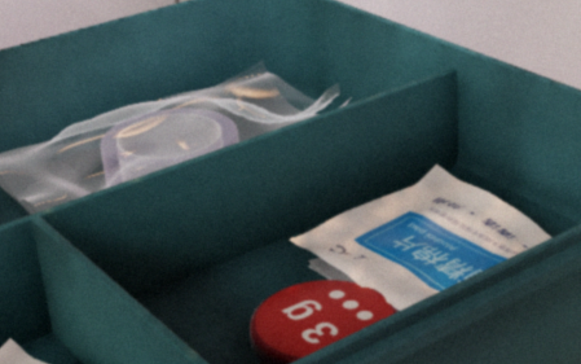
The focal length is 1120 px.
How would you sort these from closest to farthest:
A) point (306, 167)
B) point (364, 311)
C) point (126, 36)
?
point (364, 311), point (306, 167), point (126, 36)

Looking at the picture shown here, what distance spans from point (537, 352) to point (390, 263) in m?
0.044

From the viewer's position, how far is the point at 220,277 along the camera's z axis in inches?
9.15

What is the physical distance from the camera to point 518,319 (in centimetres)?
17.9

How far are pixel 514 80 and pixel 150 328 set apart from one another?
10.9cm

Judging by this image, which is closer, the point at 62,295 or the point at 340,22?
the point at 62,295

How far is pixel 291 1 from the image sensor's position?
0.304 metres

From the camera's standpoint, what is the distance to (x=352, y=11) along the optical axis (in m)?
0.285

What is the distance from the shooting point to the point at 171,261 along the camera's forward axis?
229 mm

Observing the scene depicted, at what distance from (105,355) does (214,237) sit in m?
0.045

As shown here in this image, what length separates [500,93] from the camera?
250 mm

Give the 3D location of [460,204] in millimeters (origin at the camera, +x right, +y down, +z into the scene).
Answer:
(36, 5, 241)

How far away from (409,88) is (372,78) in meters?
0.037

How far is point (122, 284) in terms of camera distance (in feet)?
0.735

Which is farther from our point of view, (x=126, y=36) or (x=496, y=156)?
(x=126, y=36)

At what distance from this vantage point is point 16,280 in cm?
21.0

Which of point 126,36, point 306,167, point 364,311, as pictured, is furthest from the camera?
point 126,36

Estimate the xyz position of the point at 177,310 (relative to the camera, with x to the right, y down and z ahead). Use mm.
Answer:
(-22, 25, 223)

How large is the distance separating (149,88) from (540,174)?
0.109 metres

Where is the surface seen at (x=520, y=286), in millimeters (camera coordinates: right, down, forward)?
(35, 16, 172)

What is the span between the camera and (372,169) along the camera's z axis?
0.833ft

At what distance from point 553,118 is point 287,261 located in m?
0.064

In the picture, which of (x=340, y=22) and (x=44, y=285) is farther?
(x=340, y=22)
